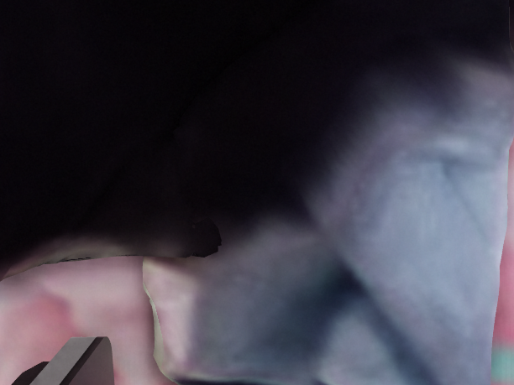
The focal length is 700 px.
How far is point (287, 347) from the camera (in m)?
0.156
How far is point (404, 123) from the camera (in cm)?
14.4
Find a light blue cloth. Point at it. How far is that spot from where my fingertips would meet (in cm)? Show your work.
Where the fingertips would meet: pixel (320, 364), depth ≈ 15.1 cm
Light blue cloth: pixel (373, 309), depth ≈ 15.2 cm
Forward = object depth - fingertip depth = 15.2 - 15.1 = 0.1 cm
Right of the fingertips ≈ 1.1 cm
Down from the fingertips ≈ -1.2 cm
Total distance = √(forward² + right² + down²) = √(0.1² + 1.1² + (-1.2)²) = 1.6 cm
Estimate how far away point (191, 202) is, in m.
0.156
